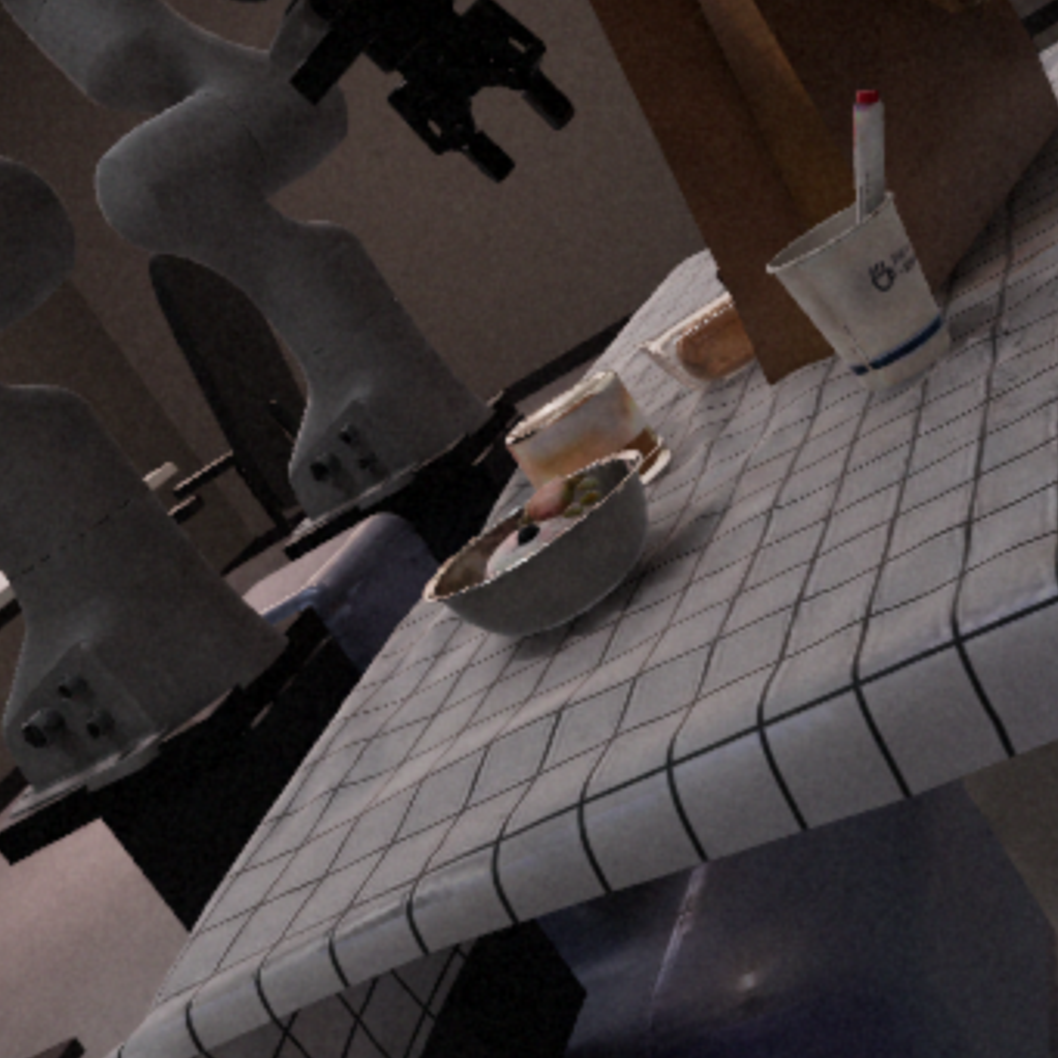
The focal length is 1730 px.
Measure the width of the white paper cup at (x=864, y=293) from the image. Use inches.
2.4 inches

how far between the white paper cup at (x=864, y=293) and the silver metal bowl at (x=581, y=560)
Use inches.
8.0 inches

What's the depth to the white paper cup at (x=864, y=293) (inches)?
34.7 inches

